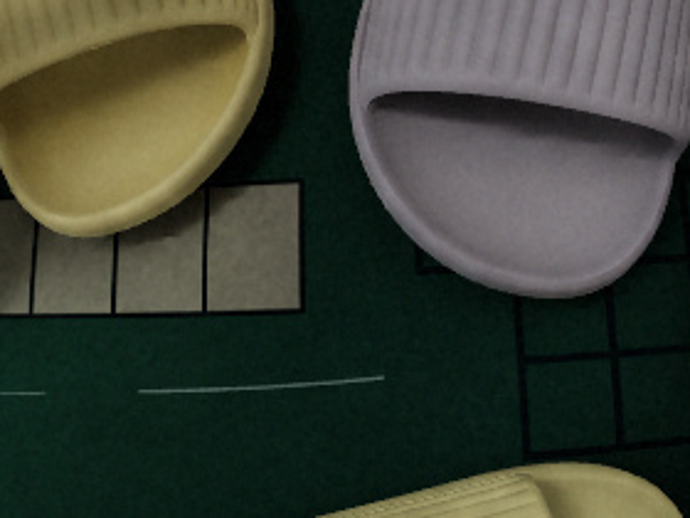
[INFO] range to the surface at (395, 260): 22.0 cm
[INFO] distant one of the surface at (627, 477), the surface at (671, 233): The surface at (671, 233)
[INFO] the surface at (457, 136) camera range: 20.8 cm
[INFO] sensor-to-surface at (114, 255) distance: 22.9 cm
